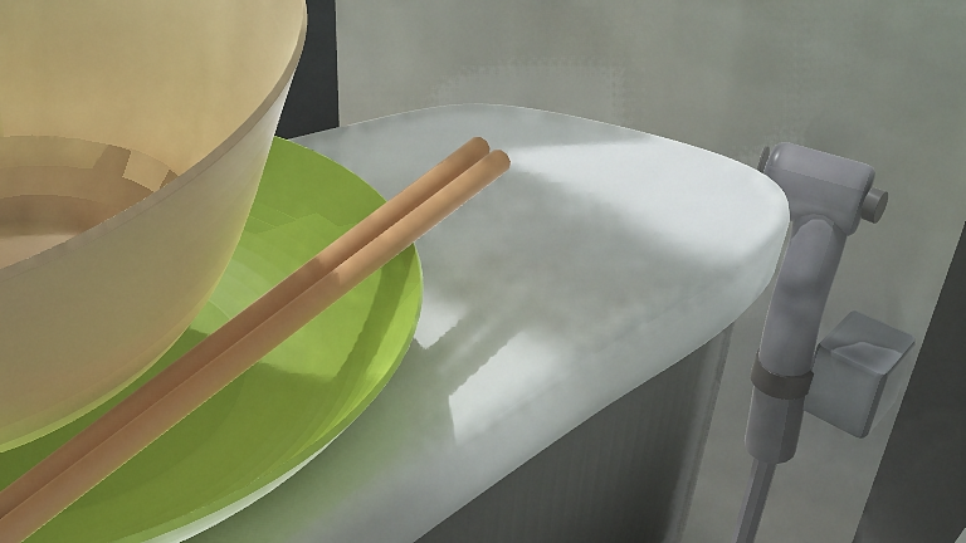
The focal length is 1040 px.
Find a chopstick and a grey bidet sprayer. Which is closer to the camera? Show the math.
Chopstick: pixel (176, 401), depth ~ 20.6 cm
Grey bidet sprayer: pixel (857, 373), depth ~ 55.4 cm
Compare the depths: 20.6 < 55.4
Closer to the camera: chopstick
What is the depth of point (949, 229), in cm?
55.3
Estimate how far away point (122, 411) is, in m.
0.202
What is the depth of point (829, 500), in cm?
67.8
